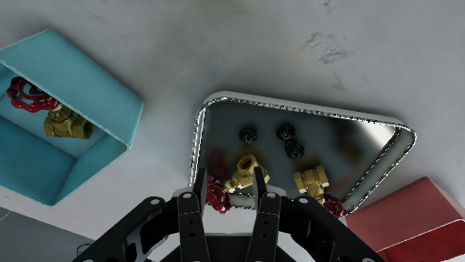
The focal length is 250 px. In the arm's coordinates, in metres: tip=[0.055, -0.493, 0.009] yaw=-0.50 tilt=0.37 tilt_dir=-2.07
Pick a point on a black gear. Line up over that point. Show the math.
Black gear: pixel (281, 130)
Spot straight below the gripper: (230, 116)
Gap right in the image: about 0.055 m
Gap up in the image: about -0.013 m
Image right, in the arm's axes = (cos(yaw), sin(yaw)) = (cos(-0.50), sin(-0.50)) = (0.878, -0.479)
Image up, in the arm's axes = (-sin(yaw), cos(yaw)) = (0.479, 0.878)
Move = gap right * image right + gap up * image up = 0.055 * (0.878, -0.479) + (-0.013) * (0.479, 0.878) = (0.042, -0.038) m
New position = tip + move = (0.055, -0.493) + (0.042, -0.038) = (0.097, -0.531) m
Distance to move = sqrt(0.042^2 + (-0.038)^2) = 0.057 m
Lined up already (within 0.02 m)? 0.057 >= 0.02, so no
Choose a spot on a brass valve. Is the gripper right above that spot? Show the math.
Brass valve: pixel (313, 188)
Spot straight below the gripper: (230, 116)
Gap right in the image: about 0.101 m
Gap up in the image: about -0.091 m
Image right, in the arm's axes = (cos(yaw), sin(yaw)) = (cos(-0.50), sin(-0.50)) = (0.878, -0.479)
Image up, in the arm's axes = (-sin(yaw), cos(yaw)) = (0.479, 0.878)
Move = gap right * image right + gap up * image up = 0.101 * (0.878, -0.479) + (-0.091) * (0.479, 0.878) = (0.045, -0.128) m
New position = tip + move = (0.055, -0.493) + (0.045, -0.128) = (0.100, -0.621) m
Distance to move = sqrt(0.045^2 + (-0.128)^2) = 0.136 m
Lined up (within 0.02 m)? 0.136 >= 0.02, so no
